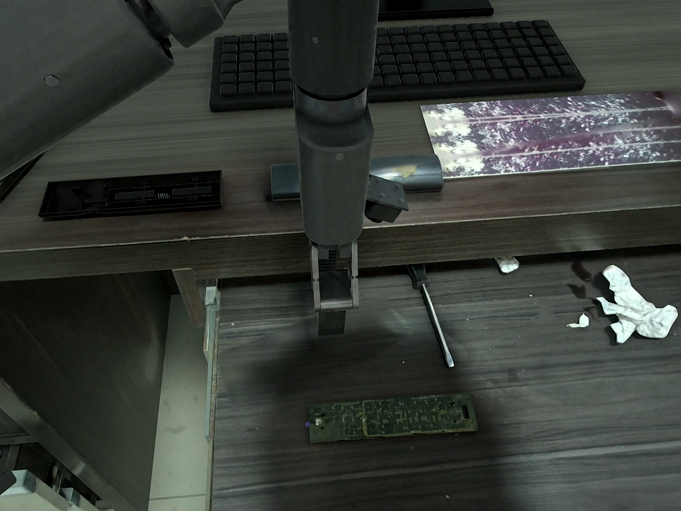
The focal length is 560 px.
Input: Grasp planning: width of the green circuit board located at column 418, row 410?
(A) 37 mm (B) 57 mm
Output: (A)
Input: Report the longest visible dimension of the green circuit board located at column 418, row 410.
(A) 77 mm (B) 158 mm
Output: (B)
Input: how long is the thing, the black remote back cover located at column 98, row 195
(A) 799 mm (B) 371 mm (C) 80 mm (D) 172 mm
Output: (D)
Input: Which is nearer to the camera, would you say: the green circuit board located at column 418, row 410 or the black handled screwdriver located at column 421, row 278?
(A) the green circuit board (B) the black handled screwdriver
Output: (A)
